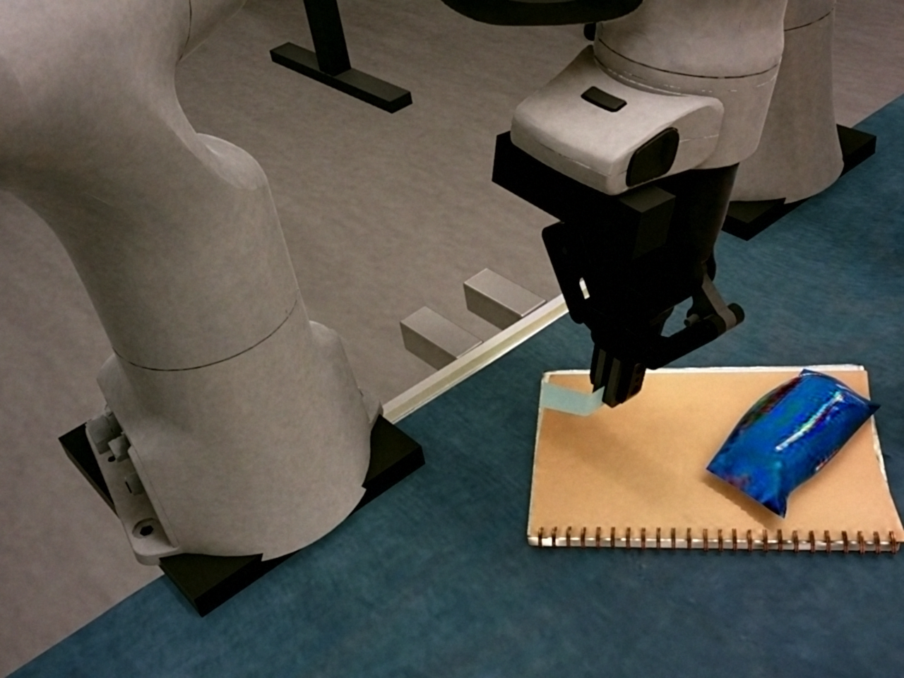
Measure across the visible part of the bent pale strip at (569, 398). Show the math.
True size ≈ 3.6 cm
Edges: (541, 397), (602, 401)
Size in pixels = √((602 - 541)² + (401 - 397)²) = 61 px
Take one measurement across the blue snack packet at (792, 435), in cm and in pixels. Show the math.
True size ≈ 5.5 cm
Edges: (754, 403), (826, 464)
Size in pixels = √((826 - 754)² + (464 - 403)²) = 94 px
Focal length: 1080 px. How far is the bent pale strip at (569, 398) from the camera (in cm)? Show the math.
Depth = focal length × true size / size in pixels = 1080 × 3.6 / 61 = 63.7 cm
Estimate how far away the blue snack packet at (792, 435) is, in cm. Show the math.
Depth = focal length × true size / size in pixels = 1080 × 5.5 / 94 = 63.2 cm
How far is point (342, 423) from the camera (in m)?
0.666
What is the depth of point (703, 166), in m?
0.503
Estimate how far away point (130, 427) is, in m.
0.624
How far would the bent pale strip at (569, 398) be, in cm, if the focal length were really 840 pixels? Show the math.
Depth = focal length × true size / size in pixels = 840 × 3.6 / 61 = 49.6 cm
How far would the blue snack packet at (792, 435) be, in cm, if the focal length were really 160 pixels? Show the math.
Depth = focal length × true size / size in pixels = 160 × 5.5 / 94 = 9.4 cm
